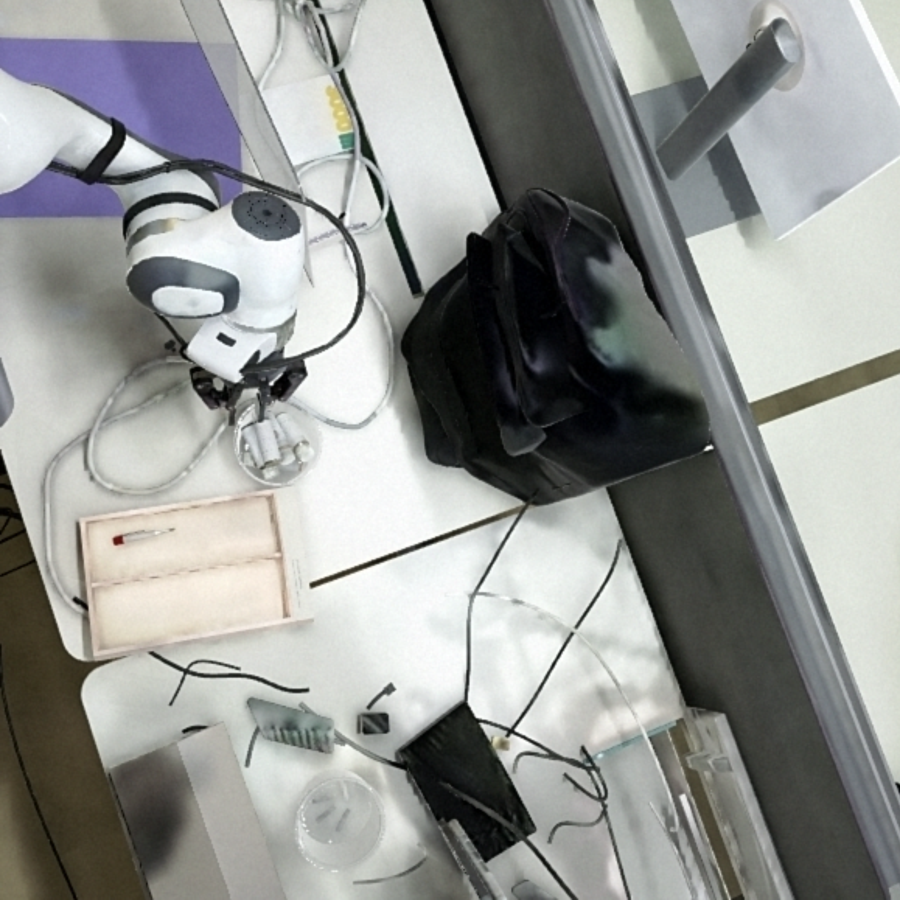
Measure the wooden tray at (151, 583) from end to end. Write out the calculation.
True size ≈ 28.2 cm
Edges: (87, 589), (305, 556)
Apparent size = √((305 - 87)² + (589 - 556)²) = 220 px
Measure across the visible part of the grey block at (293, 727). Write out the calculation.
True size ≈ 11.0 cm
Edges: (253, 716), (333, 738)
Apparent size = √((333 - 253)² + (738 - 716)²) = 83 px
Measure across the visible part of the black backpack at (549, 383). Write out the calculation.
True size ≈ 34.8 cm
Edges: (492, 219), (588, 492)
Apparent size = √((588 - 492)² + (492 - 219)²) = 289 px
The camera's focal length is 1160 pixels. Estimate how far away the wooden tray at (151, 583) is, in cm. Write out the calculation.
Depth = focal length · true size / apparent size = 1160 · 28.2 / 220 = 148.7 cm
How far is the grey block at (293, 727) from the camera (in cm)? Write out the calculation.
Depth = focal length · true size / apparent size = 1160 · 11.0 / 83 = 153.7 cm
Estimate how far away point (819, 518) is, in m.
1.751
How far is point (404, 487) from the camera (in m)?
1.626
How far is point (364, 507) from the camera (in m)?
1.609
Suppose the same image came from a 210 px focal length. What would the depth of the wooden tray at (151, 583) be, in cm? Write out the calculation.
Depth = focal length · true size / apparent size = 210 · 28.2 / 220 = 26.9 cm
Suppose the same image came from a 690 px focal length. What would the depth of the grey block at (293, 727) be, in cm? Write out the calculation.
Depth = focal length · true size / apparent size = 690 · 11.0 / 83 = 91.4 cm
